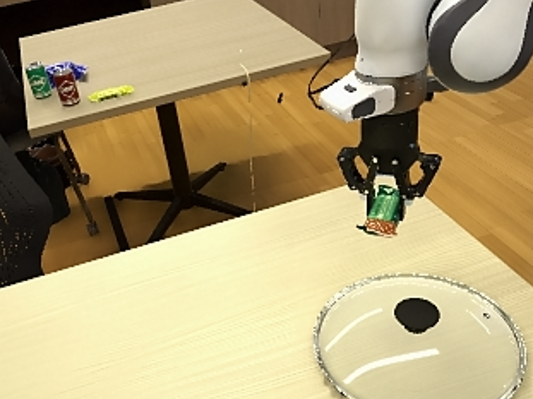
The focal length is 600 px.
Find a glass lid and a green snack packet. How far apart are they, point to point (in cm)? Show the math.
Glass lid: at (376, 333), depth ≈ 81.3 cm
Green snack packet: at (384, 202), depth ≈ 86.6 cm
Offset in the image plane ≈ 18.3 cm
Depth offset = 86.6 - 81.3 = 5.3 cm
Distance = √(offset in the image plane² + depth offset²) = √(18.3² + 5.3²) = 19.1 cm
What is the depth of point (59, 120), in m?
1.671
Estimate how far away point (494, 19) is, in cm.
57.4
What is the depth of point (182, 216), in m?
2.469
